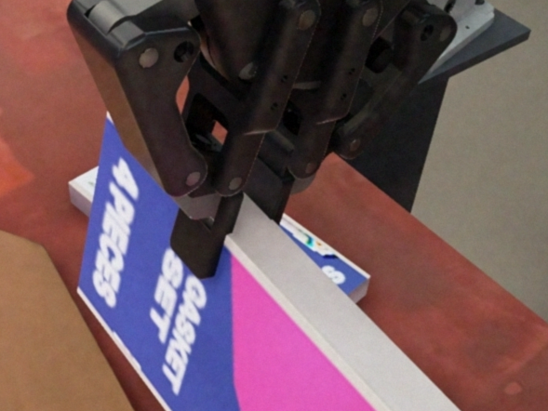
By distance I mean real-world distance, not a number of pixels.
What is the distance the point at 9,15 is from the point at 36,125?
17.3 centimetres

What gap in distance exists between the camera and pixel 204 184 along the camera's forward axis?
0.25 metres

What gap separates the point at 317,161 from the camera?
275 mm

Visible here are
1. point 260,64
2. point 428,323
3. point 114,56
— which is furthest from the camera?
point 428,323

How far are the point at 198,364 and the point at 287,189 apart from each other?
0.248ft

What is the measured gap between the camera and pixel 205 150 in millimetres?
246

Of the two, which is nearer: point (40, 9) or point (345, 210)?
point (345, 210)

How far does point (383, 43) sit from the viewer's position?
289 mm

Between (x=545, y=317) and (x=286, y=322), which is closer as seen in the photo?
(x=286, y=322)

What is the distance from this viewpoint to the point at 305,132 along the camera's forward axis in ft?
0.86

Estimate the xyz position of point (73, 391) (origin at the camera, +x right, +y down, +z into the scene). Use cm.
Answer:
(-10.9, 10.2, 45.4)

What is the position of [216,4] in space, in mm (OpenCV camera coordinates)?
(-14, -51, 210)

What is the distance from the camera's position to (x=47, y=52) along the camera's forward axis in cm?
77.3

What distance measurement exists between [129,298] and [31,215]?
31.7 cm

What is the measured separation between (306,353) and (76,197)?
15.94 inches

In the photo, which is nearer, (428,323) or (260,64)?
(260,64)

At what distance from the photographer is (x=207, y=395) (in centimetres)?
30.4

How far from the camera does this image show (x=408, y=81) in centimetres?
27.9

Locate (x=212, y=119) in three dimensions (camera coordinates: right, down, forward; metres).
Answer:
(-0.019, -0.027, 0.265)

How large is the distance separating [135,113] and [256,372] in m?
0.11

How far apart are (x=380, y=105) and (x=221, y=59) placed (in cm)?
7.1

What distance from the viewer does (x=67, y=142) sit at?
2.249 feet

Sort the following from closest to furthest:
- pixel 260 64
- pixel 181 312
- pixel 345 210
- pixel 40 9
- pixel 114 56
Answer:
pixel 114 56
pixel 260 64
pixel 181 312
pixel 345 210
pixel 40 9
